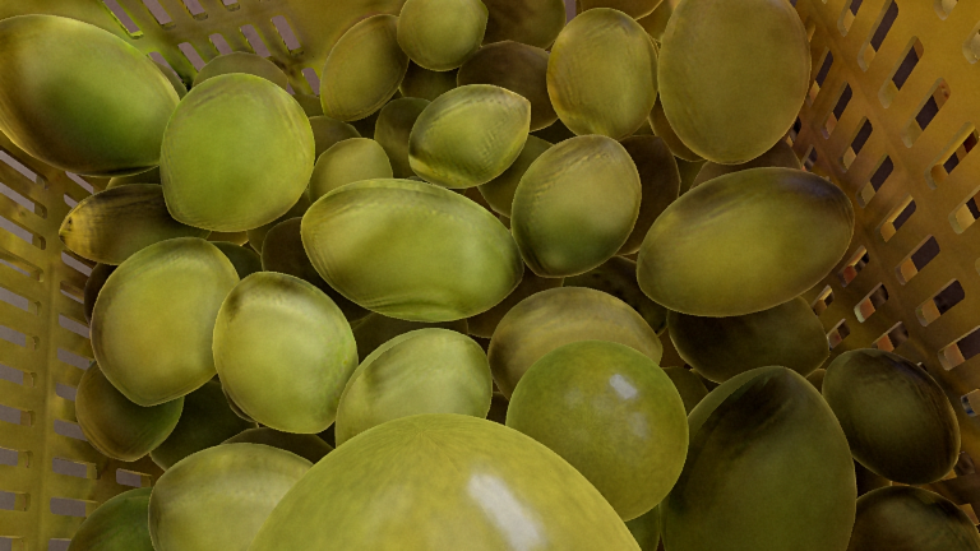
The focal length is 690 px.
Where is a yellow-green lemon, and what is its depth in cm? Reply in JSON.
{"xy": [157, 356], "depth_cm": 24.8}
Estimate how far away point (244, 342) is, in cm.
22.9
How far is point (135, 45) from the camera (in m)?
0.339
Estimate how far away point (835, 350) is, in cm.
29.8
